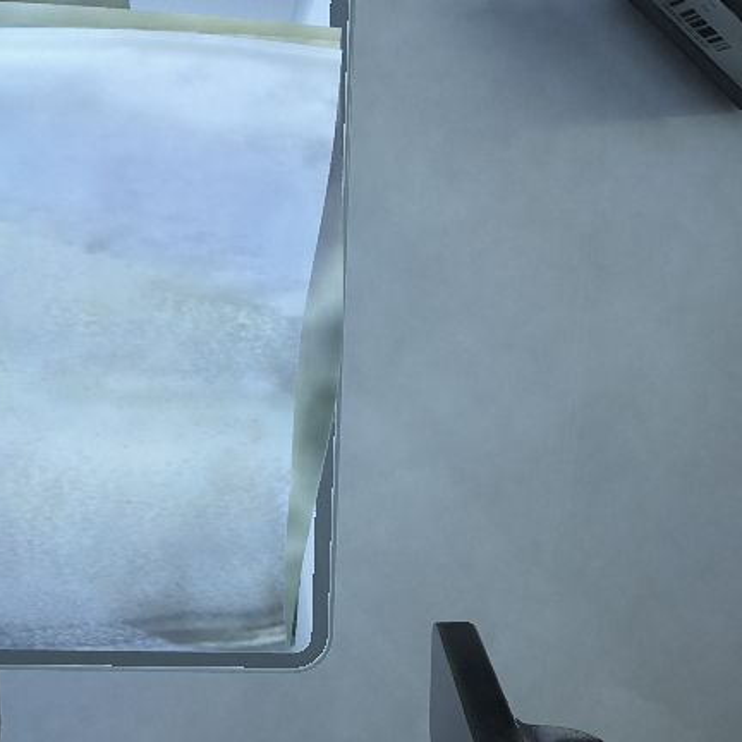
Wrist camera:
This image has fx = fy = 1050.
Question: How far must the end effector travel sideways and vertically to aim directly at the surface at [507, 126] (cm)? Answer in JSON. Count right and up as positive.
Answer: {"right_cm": 7.6, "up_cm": 8.6}

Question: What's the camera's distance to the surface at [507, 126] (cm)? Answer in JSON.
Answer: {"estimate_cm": 30.2}

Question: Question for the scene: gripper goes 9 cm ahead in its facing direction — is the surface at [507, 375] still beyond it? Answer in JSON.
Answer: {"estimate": true}

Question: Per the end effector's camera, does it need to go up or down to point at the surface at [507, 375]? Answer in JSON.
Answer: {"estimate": "up"}

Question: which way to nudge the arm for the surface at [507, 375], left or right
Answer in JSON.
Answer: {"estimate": "right"}

